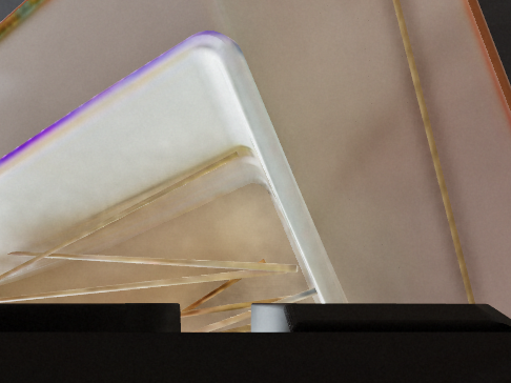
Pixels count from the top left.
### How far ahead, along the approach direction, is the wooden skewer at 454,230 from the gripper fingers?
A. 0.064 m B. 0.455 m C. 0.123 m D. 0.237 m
A

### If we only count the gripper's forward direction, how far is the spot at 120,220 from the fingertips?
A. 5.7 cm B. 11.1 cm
B

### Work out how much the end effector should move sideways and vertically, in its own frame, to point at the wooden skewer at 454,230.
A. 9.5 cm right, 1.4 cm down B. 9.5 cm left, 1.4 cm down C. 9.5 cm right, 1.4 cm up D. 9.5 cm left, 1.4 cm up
C

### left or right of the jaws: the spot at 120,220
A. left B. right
A

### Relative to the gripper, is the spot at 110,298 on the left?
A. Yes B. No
A

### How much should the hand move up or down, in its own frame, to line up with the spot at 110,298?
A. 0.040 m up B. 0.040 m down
B

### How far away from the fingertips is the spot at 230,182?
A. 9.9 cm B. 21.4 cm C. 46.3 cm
A

